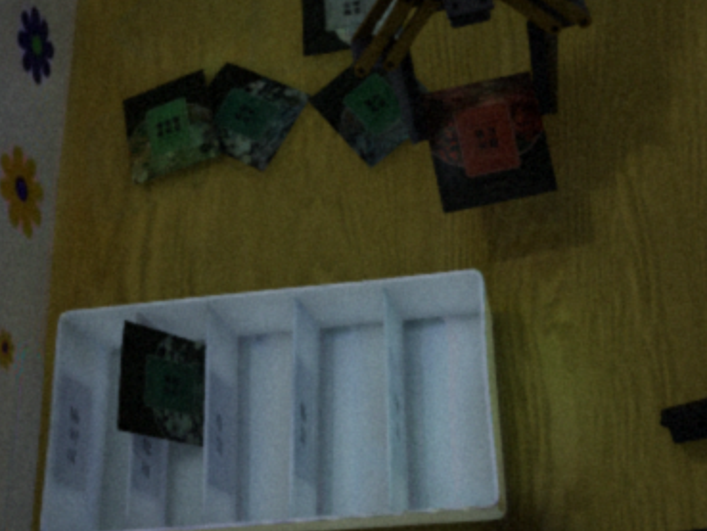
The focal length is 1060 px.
* **depth reading for pixel (311, 31):** 35.8 inches
* **pixel (347, 376) to the red tea bag located at (481, 161) dist:** 7.5 inches
* **nearest pick (the green tea bag located at (182, 123), the white tea caddy located at (322, 453)):** The white tea caddy
* **estimated depth of pixel (75, 324):** 31.0 inches
* **the red tea bag located at (481, 161) z-depth:** 28.5 inches
* **distance from the white tea caddy located at (322, 453) to the green tea bag located at (182, 123):** 12.1 inches
